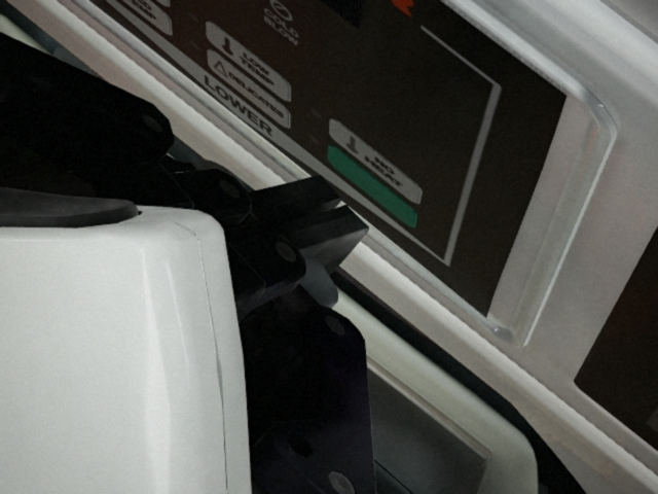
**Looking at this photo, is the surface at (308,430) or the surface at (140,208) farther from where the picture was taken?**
the surface at (308,430)

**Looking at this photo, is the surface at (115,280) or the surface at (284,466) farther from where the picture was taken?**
the surface at (284,466)

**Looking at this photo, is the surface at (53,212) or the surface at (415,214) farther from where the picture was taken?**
the surface at (415,214)

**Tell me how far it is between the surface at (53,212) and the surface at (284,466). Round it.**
12 cm

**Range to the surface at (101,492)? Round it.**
27 cm

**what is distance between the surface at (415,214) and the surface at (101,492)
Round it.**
23 cm

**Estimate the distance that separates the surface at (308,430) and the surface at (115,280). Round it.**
13 cm

